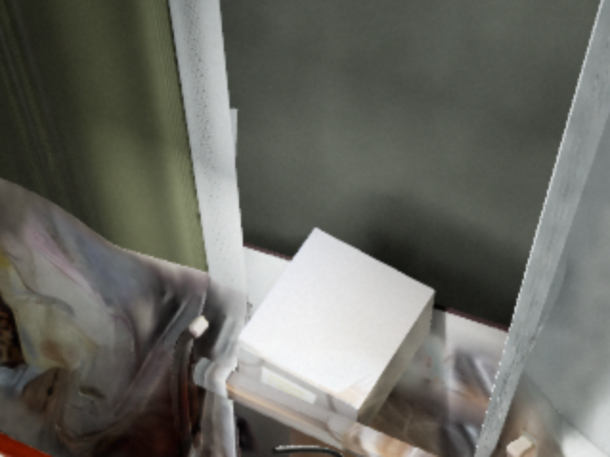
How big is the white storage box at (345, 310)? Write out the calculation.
True span: about 18.6 cm
Edge pixels: (300, 397), (373, 258)
Span in pixels = sqrt((373 - 300)^2 + (397 - 258)^2) = 157 px
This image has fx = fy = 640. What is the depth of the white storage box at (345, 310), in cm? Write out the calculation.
Distance = focal length * true span / span in pixels = 640 * 18.6 / 157 = 75.8 cm
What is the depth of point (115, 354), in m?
1.328
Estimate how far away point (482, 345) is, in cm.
76.4
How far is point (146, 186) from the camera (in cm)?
84.0
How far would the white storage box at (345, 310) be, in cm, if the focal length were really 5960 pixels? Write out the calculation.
Distance = focal length * true span / span in pixels = 5960 * 18.6 / 157 = 706.1 cm
